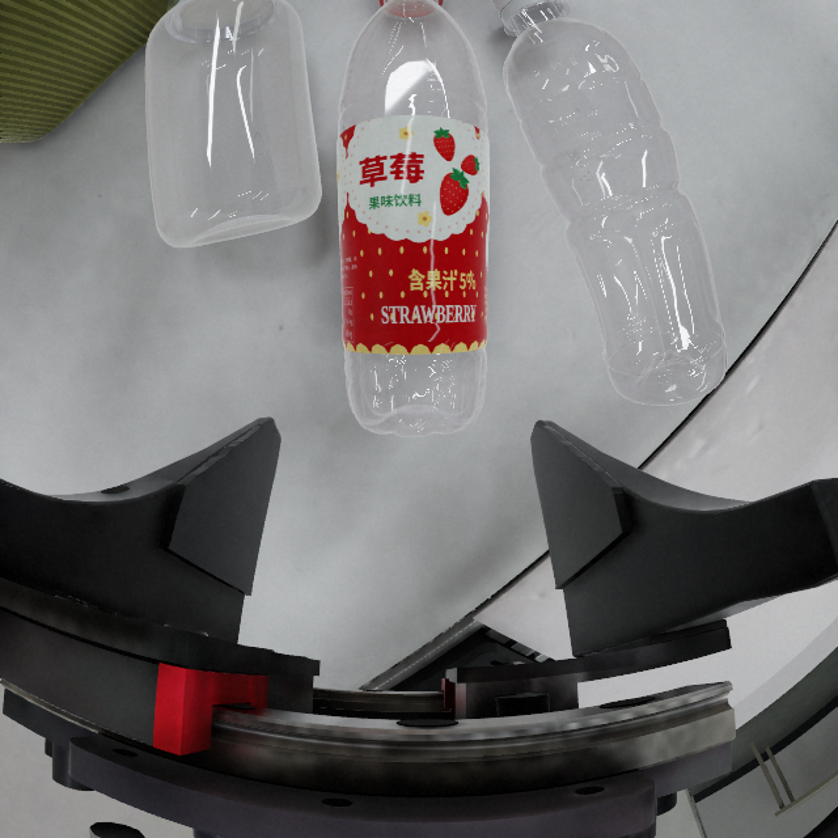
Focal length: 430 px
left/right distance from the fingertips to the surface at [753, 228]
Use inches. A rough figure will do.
8 inches right
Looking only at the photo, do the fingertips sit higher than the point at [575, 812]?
yes
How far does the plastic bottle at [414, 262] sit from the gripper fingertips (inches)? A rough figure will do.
2 inches
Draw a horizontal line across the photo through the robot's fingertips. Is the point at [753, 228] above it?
yes
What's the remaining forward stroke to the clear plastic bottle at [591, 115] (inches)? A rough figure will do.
3 inches
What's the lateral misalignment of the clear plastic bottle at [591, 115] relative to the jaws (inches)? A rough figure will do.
3 inches right
